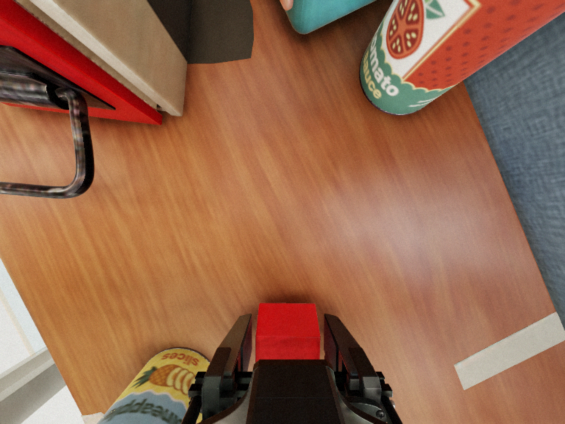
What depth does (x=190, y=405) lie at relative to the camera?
0.080 metres

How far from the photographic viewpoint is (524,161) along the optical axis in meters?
0.127

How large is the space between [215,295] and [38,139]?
18.5 centimetres

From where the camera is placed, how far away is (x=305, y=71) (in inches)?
5.38

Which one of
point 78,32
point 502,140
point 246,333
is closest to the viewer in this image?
point 78,32

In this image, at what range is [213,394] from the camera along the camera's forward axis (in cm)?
7.9

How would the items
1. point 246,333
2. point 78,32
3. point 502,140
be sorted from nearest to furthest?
1. point 78,32
2. point 246,333
3. point 502,140

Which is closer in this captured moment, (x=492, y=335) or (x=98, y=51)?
(x=98, y=51)

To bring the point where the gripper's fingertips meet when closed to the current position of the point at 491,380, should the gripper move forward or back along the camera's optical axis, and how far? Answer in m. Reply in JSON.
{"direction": "forward", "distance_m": 0.018}

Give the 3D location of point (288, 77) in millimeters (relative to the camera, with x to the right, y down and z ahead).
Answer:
(4, -105, 137)

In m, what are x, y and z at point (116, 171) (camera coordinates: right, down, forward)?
(-0.132, -0.032, 0.138)

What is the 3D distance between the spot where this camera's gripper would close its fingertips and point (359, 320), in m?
0.063

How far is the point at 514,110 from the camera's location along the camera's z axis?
0.120 metres

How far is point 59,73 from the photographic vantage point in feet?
0.274

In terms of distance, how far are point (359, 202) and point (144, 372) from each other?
0.206 m

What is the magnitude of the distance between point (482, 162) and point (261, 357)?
222 millimetres

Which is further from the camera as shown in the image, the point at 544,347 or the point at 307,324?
the point at 544,347

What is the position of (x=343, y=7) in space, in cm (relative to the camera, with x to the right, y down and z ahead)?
(4.1, -13.7, 11.7)

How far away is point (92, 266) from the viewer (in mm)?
142

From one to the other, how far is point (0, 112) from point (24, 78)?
0.107 meters

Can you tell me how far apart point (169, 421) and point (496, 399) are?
0.856 feet

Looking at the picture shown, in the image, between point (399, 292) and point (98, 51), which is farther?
point (399, 292)

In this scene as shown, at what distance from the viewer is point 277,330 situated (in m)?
0.111

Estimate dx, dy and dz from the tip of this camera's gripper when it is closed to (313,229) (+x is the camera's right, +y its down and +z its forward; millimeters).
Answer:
(22, -76, 10)

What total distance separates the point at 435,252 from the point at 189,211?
205 mm

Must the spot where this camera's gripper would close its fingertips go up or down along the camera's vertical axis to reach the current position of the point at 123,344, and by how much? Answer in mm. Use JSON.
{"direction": "down", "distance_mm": 20}

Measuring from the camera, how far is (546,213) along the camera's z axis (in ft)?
0.419
